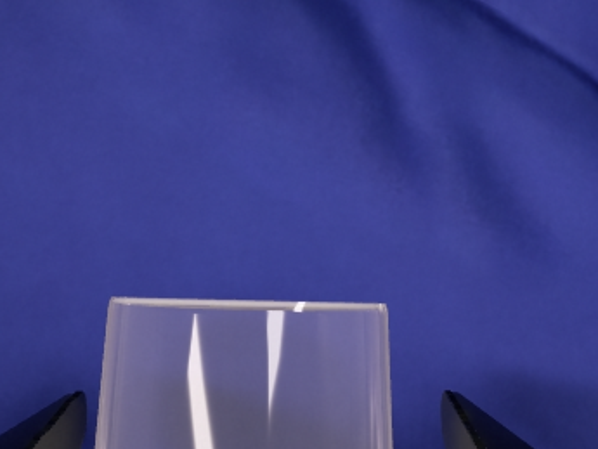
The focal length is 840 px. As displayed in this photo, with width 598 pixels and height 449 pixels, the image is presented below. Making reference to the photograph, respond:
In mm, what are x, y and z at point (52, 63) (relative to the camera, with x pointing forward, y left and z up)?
(154, 45, 30)

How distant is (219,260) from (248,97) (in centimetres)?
3.1

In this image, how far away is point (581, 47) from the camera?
166mm

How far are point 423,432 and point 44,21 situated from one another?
4.09 inches

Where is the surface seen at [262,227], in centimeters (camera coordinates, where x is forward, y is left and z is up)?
(15.7, 0.7, -0.1)

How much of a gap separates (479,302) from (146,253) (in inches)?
2.51

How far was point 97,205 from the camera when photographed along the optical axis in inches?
6.05

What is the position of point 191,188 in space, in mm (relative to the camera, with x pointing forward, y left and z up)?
(156, 20, 7)

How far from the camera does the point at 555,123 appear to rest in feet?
0.54

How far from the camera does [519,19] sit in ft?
0.54

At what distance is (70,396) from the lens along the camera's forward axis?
0.438 feet

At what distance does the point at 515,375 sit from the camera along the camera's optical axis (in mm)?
162

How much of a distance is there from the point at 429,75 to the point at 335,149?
0.02m

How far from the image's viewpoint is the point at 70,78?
154 mm

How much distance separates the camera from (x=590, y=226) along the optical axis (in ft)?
0.54

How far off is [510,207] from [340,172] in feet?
0.11

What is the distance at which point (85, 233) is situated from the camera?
15.3cm
